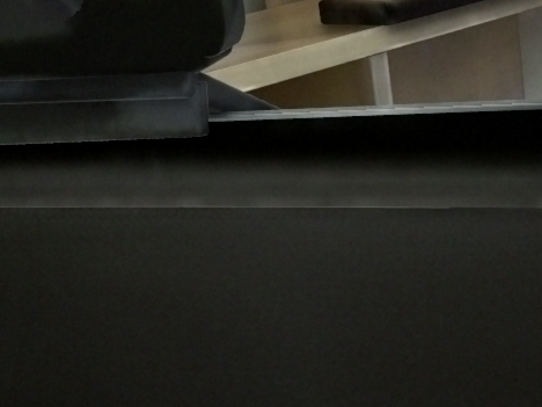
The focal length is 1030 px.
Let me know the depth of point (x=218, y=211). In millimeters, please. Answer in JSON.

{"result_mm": 191}

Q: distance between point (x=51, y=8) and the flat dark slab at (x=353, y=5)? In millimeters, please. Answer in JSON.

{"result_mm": 521}

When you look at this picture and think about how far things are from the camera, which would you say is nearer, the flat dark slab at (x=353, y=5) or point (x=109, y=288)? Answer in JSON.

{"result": "point (x=109, y=288)"}

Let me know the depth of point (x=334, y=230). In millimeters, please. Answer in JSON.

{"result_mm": 181}

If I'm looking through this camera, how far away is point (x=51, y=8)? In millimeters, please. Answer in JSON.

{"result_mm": 185}

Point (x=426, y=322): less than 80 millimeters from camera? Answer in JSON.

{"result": false}

